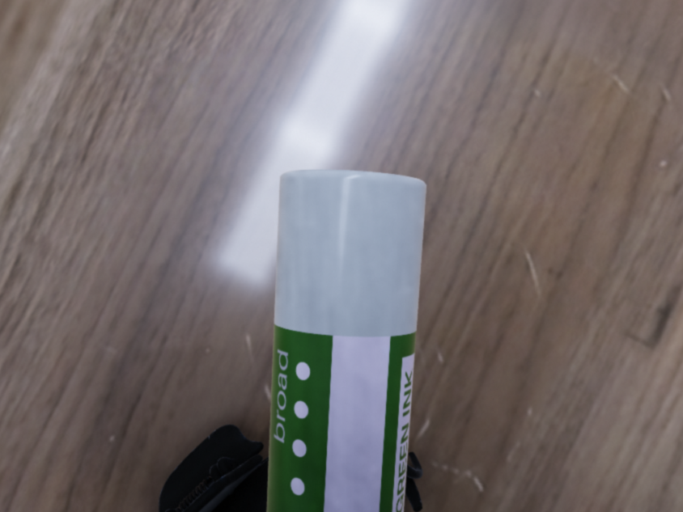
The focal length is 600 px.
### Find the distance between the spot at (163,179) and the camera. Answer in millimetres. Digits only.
199

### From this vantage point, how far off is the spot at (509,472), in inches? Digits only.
7.7

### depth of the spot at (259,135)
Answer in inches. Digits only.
7.8

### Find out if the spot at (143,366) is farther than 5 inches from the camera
yes

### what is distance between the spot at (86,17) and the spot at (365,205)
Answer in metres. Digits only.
0.175

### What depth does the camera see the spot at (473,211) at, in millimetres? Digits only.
196

